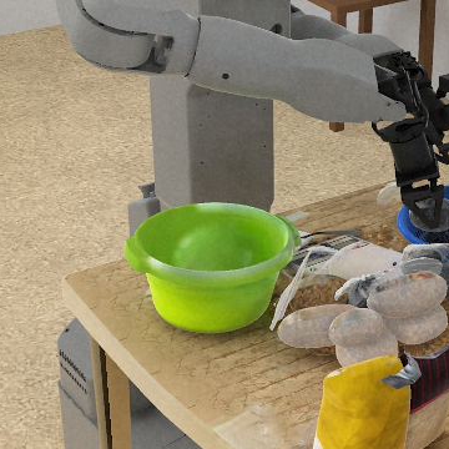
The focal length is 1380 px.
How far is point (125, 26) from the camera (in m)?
1.92
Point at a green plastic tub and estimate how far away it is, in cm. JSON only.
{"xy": [213, 288], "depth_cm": 214.8}
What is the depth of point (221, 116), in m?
2.52
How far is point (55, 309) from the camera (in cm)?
371.6
